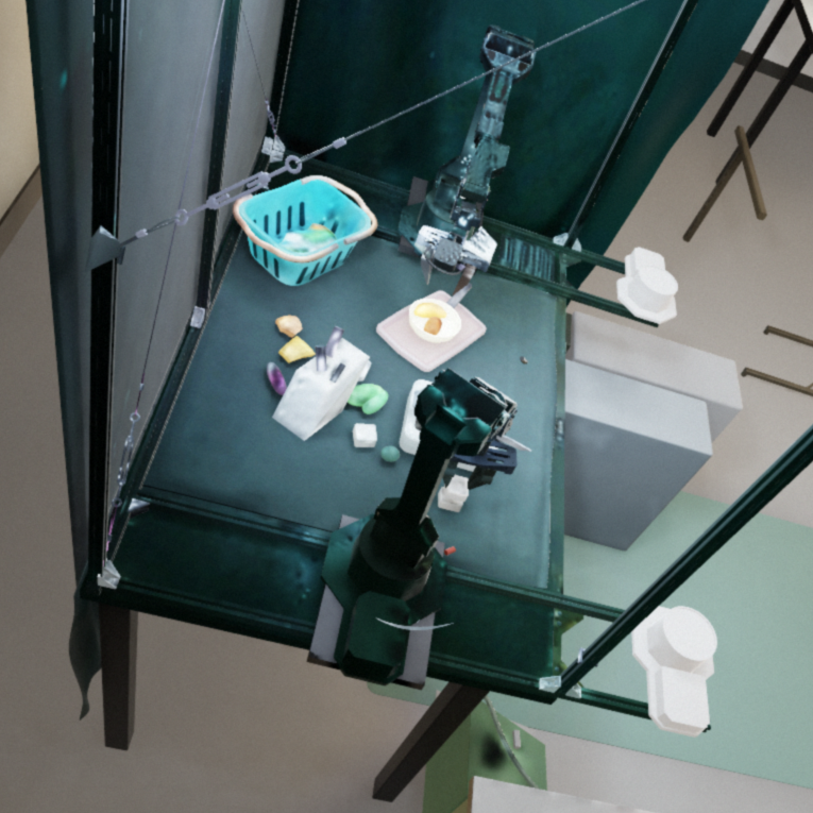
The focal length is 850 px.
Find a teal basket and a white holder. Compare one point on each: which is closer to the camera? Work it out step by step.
Teal basket: pixel (340, 214), depth ≈ 182.5 cm
White holder: pixel (327, 390), depth ≈ 152.6 cm
Compare the depths: 152.6 < 182.5
Closer: white holder
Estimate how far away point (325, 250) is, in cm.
168.6
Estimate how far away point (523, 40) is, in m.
1.66
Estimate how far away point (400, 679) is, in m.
1.30
